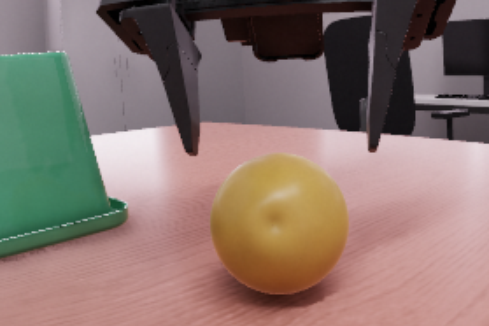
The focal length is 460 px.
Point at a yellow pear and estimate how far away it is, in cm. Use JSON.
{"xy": [295, 216], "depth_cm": 17.1}
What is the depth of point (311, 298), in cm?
19.6
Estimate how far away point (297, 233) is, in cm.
17.1
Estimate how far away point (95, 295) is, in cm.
21.5
